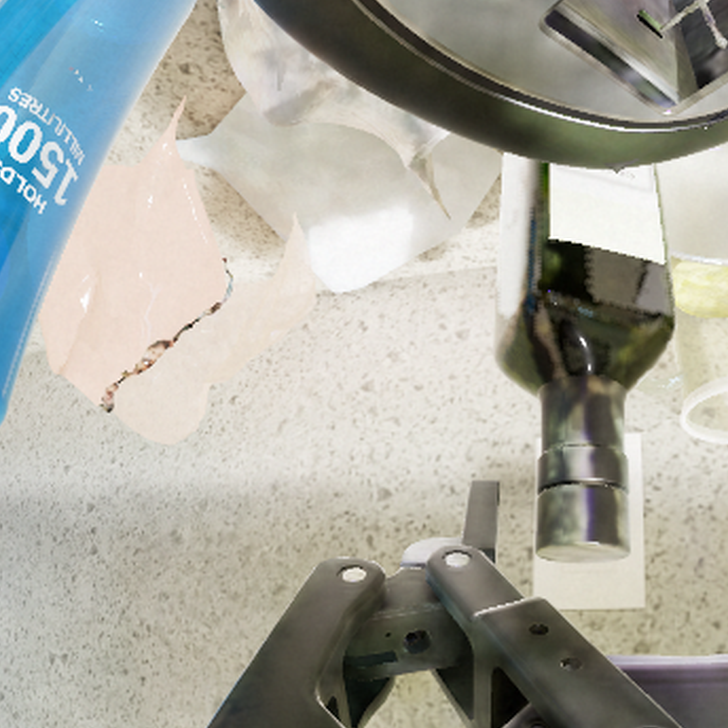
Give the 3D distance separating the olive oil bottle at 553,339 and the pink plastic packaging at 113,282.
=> ~12.4 inches
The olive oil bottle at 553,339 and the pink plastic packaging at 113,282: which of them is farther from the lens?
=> The pink plastic packaging
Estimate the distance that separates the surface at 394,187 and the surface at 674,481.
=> ~10.5 inches
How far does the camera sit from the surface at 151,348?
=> ~16.0 inches
